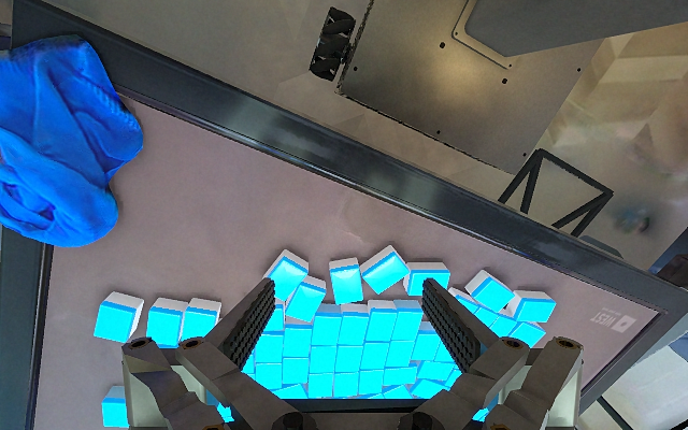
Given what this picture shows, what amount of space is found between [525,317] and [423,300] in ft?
1.07

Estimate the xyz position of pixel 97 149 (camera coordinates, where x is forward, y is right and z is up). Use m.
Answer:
(0.260, -0.224, 0.059)

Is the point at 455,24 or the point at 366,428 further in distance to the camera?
the point at 455,24

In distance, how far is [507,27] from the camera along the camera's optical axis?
1.800 feet

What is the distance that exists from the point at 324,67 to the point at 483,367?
85.2cm

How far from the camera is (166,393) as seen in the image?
0.08 metres

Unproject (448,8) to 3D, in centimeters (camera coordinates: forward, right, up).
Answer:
(64.2, 23.5, 46.4)

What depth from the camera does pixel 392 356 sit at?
0.41 meters

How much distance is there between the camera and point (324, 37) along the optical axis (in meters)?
0.79

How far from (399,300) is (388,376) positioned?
0.12m

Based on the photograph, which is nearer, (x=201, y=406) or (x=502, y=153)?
(x=201, y=406)

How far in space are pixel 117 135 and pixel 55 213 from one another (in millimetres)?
94

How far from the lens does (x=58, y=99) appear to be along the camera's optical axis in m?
0.25

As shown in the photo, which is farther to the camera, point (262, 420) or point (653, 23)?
point (653, 23)

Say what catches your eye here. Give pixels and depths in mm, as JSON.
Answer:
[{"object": "mahjong tile", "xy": [497, 291], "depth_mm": 386}]

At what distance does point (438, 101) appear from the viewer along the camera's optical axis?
2.351ft

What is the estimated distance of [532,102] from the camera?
742mm

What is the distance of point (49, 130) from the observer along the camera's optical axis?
24.8cm
